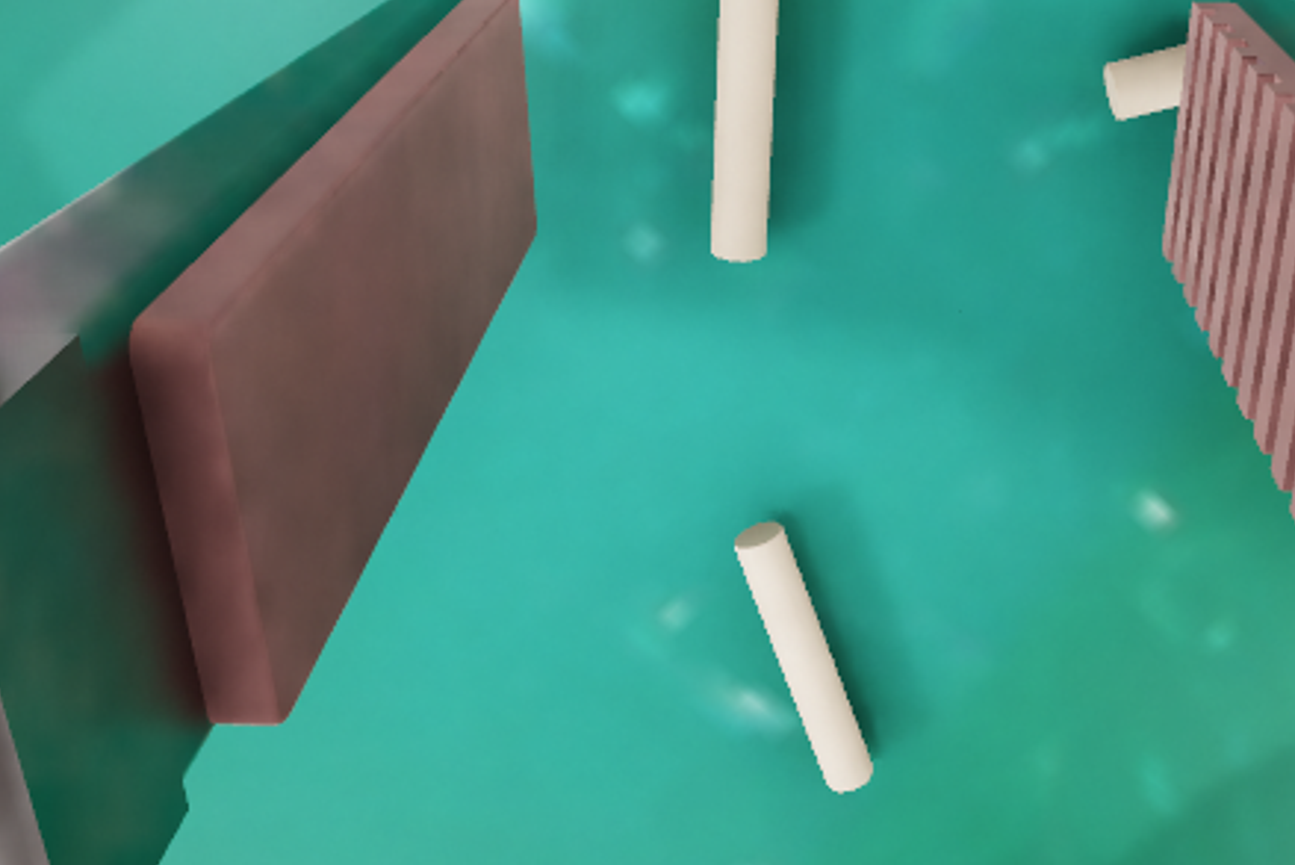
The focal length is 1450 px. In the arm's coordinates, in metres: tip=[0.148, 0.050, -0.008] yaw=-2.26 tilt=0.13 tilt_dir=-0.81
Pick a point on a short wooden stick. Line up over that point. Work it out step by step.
Short wooden stick: at (842, 730)
Spot straight below the gripper: (846, 66)
Error right in the picture ≈ 0.001 m
Error up in the picture ≈ -0.068 m
Picture right, in the arm's axes = (cos(yaw), sin(yaw)) = (cos(-2.26), sin(-2.26)) = (-0.636, -0.772)
Picture up, in the arm's axes = (-sin(yaw), cos(yaw)) = (0.772, -0.636)
Move = error right × picture right + error up × picture up = 0.001 × (-0.636, -0.772) + (-0.068) × (0.772, -0.636) = (-0.053, 0.042) m
New position = tip + move = (0.148, 0.050) + (-0.053, 0.042) = (0.095, 0.092) m
Distance to move = √((-0.053)² + 0.042²) = 0.068 m
Lined up before the move (within 0.02 m)? 0.068 ≥ 0.02, so no
